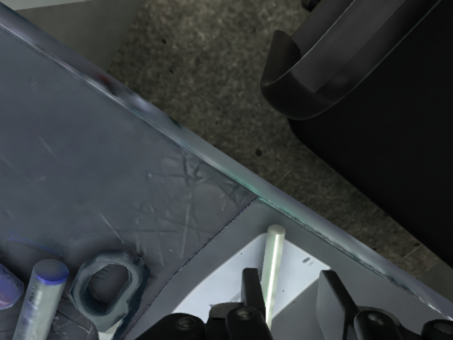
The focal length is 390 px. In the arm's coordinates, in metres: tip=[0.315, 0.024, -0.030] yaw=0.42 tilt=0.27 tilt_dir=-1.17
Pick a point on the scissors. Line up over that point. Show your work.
Scissors: at (123, 312)
Where the gripper would land: (281, 253)
Gap right in the picture: about -0.078 m
Gap up in the picture: about -0.035 m
Picture right, in the arm's axes = (cos(yaw), sin(yaw)) = (cos(0.42), sin(0.42)) = (0.913, 0.408)
Picture up, in the arm's axes = (-sin(yaw), cos(yaw)) = (-0.408, 0.913)
Move = gap right * picture right + gap up * picture up = -0.078 * (0.913, 0.408) + (-0.035) * (-0.408, 0.913) = (-0.057, -0.064) m
Goal = tip + move = (0.315, 0.024) + (-0.057, -0.064) = (0.258, -0.040) m
Distance to move = sqrt((-0.057)^2 + (-0.064)^2) = 0.086 m
Already lined up (within 0.02 m)? 0.086 >= 0.02, so no
